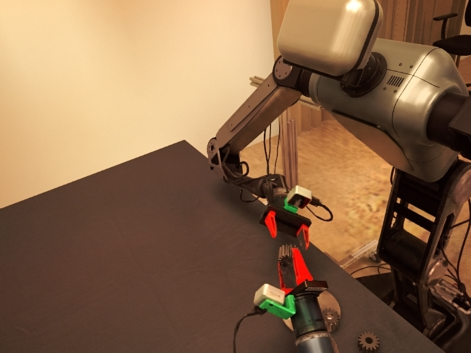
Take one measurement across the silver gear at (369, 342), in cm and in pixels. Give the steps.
Actual size ≈ 4.2 cm
Endpoints: (358, 342), (379, 342)
Size in pixels = 379 − 358 = 21 px
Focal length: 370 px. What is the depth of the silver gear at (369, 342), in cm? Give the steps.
Depth = focal length × actual size / size in pixels = 370 × 4.2 / 21 = 74.0 cm
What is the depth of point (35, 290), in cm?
104.1
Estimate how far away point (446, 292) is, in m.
1.51
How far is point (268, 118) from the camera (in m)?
1.03
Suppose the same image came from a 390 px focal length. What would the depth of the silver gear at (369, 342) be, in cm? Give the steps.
Depth = focal length × actual size / size in pixels = 390 × 4.2 / 21 = 78.0 cm
